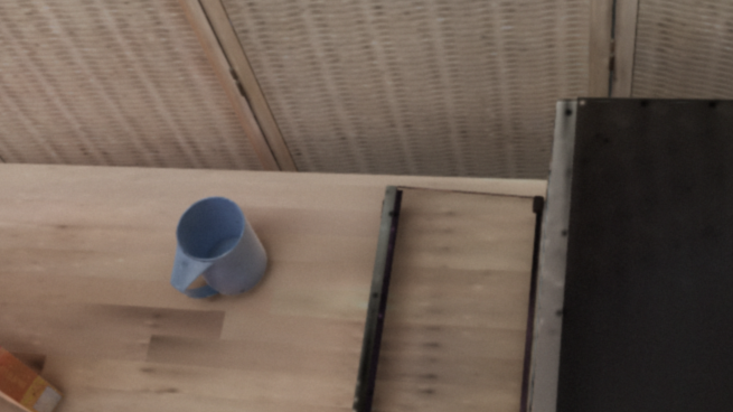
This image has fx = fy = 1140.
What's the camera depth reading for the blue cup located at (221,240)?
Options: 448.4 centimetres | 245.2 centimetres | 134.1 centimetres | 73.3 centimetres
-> 134.1 centimetres
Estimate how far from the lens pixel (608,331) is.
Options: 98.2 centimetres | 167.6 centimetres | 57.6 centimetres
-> 98.2 centimetres
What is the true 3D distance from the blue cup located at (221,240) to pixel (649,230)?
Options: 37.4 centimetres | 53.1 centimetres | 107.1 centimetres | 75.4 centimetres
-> 53.1 centimetres
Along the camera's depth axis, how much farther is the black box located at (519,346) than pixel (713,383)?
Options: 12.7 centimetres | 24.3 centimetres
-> 24.3 centimetres
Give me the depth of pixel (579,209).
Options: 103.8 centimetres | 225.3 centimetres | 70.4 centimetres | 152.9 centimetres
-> 103.8 centimetres
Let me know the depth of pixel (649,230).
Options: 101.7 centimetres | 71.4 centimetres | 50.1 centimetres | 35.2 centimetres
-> 101.7 centimetres
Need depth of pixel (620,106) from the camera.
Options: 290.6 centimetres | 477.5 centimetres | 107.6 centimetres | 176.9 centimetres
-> 107.6 centimetres
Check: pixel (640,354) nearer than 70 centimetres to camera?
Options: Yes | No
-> No
